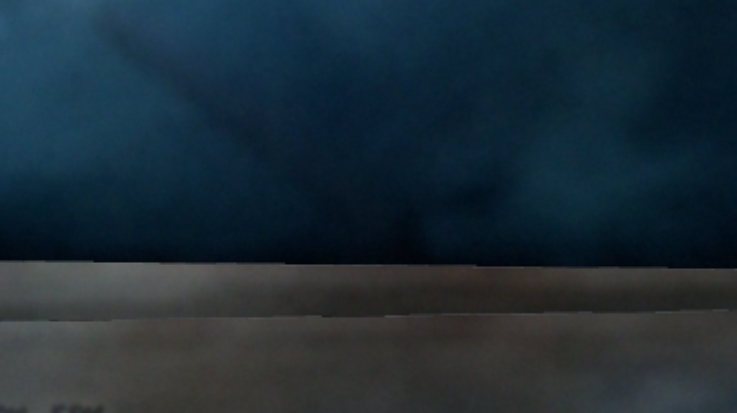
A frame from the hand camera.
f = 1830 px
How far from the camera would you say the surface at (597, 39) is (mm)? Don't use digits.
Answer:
One hundred twenty-five millimetres.
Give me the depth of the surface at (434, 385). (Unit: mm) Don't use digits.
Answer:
One hundred twenty millimetres.
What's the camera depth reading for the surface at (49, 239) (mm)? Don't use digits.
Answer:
One hundred twenty-six millimetres.
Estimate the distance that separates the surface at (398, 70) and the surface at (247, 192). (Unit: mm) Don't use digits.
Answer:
Thirteen millimetres.
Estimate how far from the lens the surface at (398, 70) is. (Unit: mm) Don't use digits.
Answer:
One hundred twenty-five millimetres.
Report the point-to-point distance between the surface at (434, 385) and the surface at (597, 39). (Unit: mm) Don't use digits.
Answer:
Twenty-six millimetres.
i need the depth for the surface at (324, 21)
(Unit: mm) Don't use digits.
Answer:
One hundred twenty-five millimetres.
